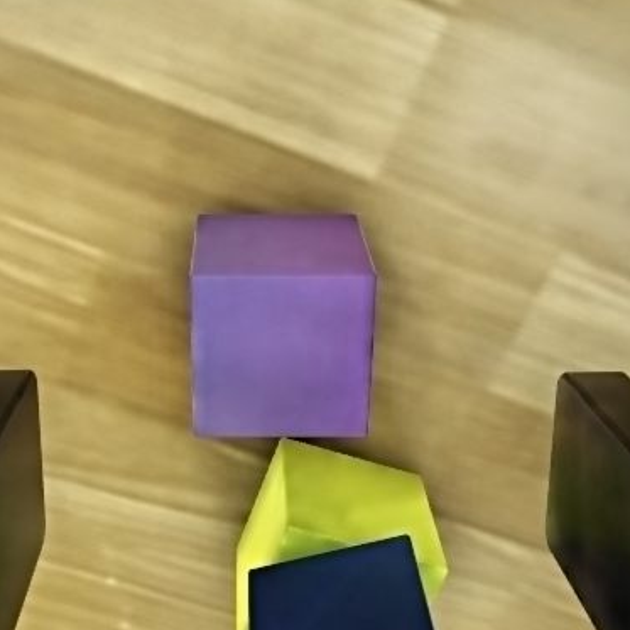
* **range to the purple cube seen at 303,357:** 13 cm
